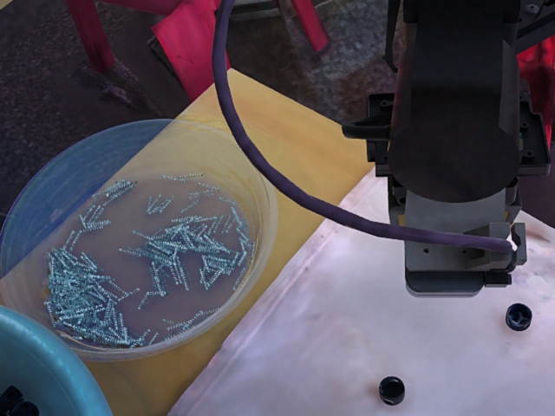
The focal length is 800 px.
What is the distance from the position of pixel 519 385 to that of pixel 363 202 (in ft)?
0.58

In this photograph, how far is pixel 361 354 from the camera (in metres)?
0.54

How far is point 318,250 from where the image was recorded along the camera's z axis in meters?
0.59

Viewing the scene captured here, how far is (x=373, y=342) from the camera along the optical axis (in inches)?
21.44

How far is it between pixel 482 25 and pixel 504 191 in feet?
0.39

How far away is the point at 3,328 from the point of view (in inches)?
19.10

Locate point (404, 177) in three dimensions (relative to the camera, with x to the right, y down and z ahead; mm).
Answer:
(57, -14, 363)

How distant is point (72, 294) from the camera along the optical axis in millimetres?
599

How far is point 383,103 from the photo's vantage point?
1.614ft

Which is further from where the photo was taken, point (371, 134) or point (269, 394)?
point (269, 394)

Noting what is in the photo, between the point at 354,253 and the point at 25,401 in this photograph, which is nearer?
the point at 25,401

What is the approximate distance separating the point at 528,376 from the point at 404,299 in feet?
0.32

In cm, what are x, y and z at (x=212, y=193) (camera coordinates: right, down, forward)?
(-5.2, -1.1, 63.9)

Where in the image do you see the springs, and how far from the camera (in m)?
[177, 246], 0.613 m

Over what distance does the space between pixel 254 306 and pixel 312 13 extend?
3.172ft

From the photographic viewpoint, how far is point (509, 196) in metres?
0.46

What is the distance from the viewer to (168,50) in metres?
1.18

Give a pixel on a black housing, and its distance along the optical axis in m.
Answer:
(395, 392), 0.521 m

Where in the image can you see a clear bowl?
(134, 148)

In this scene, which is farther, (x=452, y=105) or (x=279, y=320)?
(x=279, y=320)
